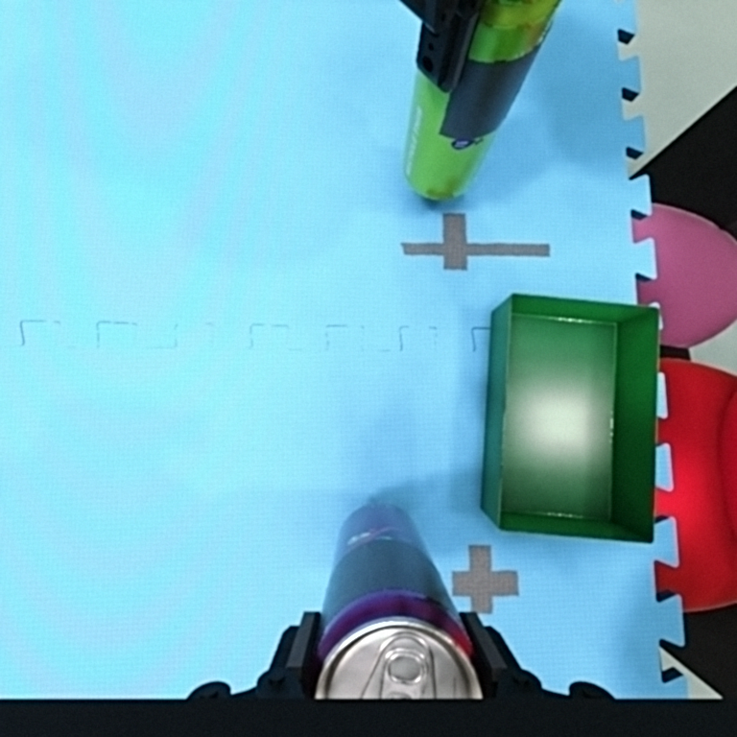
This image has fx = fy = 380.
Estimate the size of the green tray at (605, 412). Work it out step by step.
Physical span ≈ 16.8 cm
Edges: (566, 537), (579, 299)
Apparent span = √((579 − 566)² + (537 − 299)²) = 238 px
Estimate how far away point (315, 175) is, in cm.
31.9
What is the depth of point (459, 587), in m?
0.286
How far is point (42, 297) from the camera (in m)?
0.306
